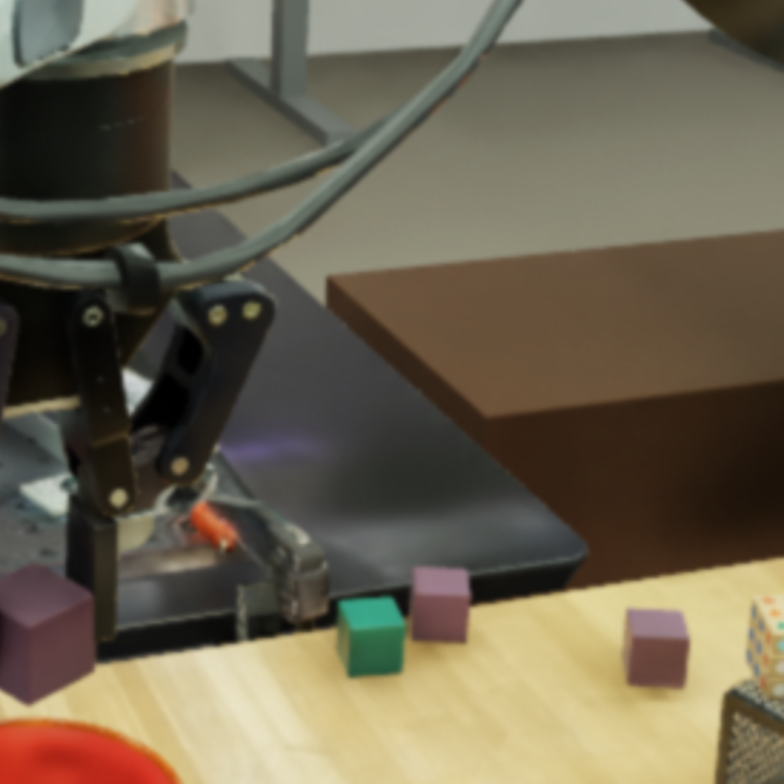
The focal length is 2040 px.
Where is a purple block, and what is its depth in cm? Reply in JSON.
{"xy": [32, 670], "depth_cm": 55.3}
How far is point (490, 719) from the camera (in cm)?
88.3
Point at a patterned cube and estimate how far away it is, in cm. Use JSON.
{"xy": [779, 636], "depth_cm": 78.0}
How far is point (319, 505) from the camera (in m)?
1.076
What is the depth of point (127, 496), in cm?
55.7
